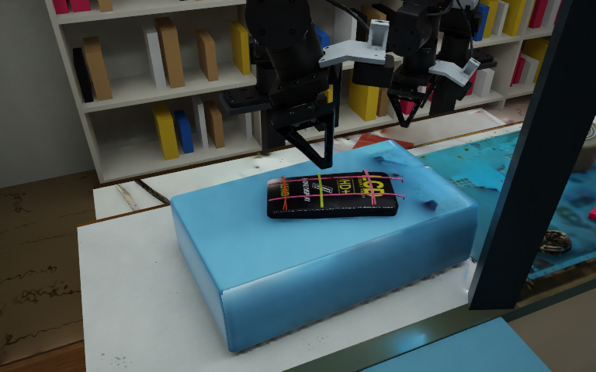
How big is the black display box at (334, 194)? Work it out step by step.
Actual size: about 15.7 cm
Edge pixels: (267, 197), (394, 192)
Size in the image = sqrt((394 - 267)^2 + (197 - 192)^2) = 127 px
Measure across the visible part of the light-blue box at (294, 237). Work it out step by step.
Actual size: about 34.6 cm
Edge pixels: (193, 278), (445, 178)
Size in the image = sqrt((445 - 193)^2 + (278 - 178)^2) = 271 px
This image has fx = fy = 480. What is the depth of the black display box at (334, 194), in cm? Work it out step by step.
Distance = focal length * actual size / size in the image = 480 * 15.7 / 127 = 59.3 cm
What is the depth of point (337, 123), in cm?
62.1
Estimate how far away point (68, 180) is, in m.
2.124
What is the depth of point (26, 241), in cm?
181.2
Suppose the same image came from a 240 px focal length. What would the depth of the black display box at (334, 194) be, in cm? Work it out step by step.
Distance = focal length * actual size / size in the image = 240 * 15.7 / 127 = 29.7 cm
